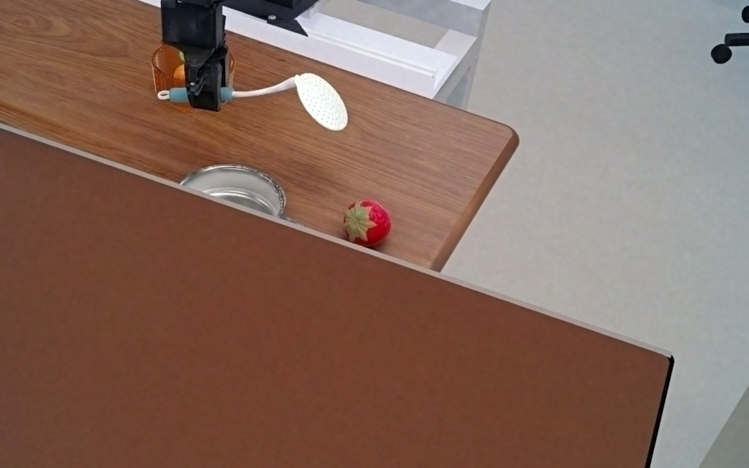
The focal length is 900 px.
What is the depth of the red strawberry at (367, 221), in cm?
76.6
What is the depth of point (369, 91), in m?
0.987
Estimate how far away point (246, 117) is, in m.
0.919
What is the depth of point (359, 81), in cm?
100.0
